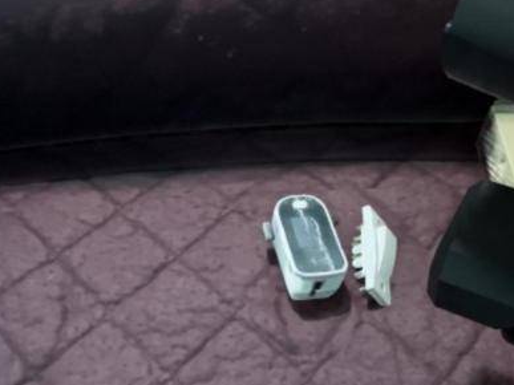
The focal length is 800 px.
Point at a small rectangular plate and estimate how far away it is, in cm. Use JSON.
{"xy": [372, 238], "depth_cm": 45.7}
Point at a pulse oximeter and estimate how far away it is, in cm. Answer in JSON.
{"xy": [307, 243], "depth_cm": 43.9}
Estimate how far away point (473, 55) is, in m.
0.269
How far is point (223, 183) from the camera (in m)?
0.507
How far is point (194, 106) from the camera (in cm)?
49.4
